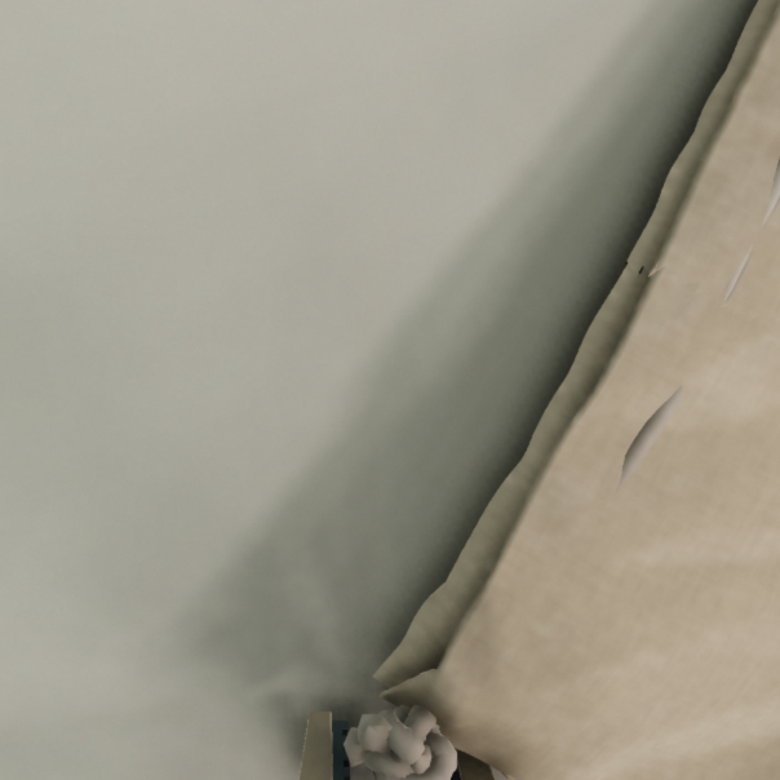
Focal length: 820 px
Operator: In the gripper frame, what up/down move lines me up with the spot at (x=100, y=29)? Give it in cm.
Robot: 13.6 cm up
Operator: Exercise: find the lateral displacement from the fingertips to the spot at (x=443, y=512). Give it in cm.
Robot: 1.0 cm right
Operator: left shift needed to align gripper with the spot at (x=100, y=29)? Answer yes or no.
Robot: yes
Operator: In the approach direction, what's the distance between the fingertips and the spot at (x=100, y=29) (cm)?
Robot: approximately 2.1 cm
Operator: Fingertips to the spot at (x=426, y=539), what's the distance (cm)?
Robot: approximately 4.4 cm
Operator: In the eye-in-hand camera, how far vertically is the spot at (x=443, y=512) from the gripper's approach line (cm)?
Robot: 4.8 cm up
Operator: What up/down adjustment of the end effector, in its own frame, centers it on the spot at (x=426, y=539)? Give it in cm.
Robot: 4.2 cm up
